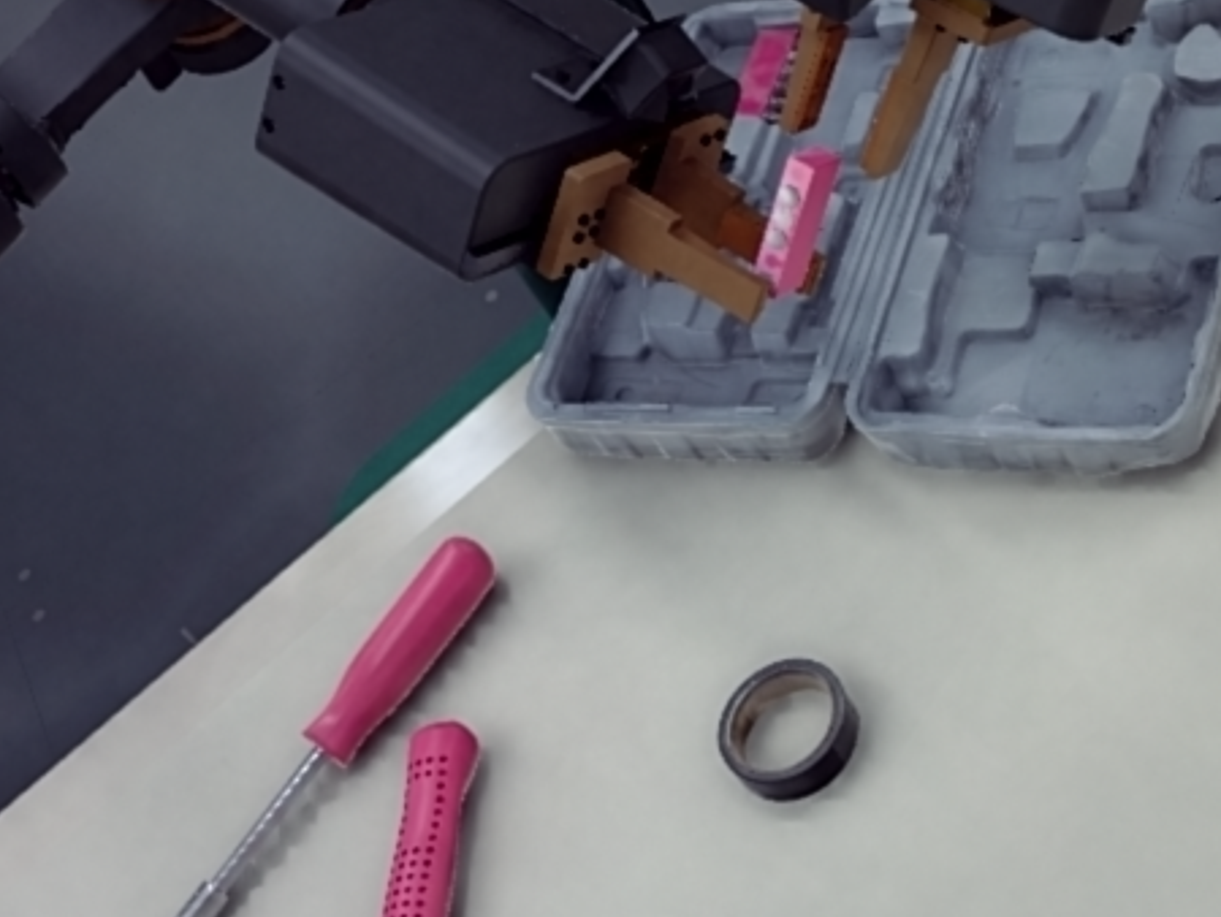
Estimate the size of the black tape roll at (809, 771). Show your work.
Real span: about 4.3 cm
Opposite edges: (739, 781), (839, 681)
Span in pixels = sqrt((839 - 739)^2 + (781 - 681)^2) = 141 px
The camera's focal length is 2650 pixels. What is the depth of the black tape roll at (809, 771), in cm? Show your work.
Depth = focal length * real span / span in pixels = 2650 * 4.3 / 141 = 80.8 cm
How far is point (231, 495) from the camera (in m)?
2.132
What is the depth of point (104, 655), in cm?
207.6
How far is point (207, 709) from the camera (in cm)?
93.2
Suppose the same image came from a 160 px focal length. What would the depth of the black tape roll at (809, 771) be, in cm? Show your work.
Depth = focal length * real span / span in pixels = 160 * 4.3 / 141 = 4.9 cm
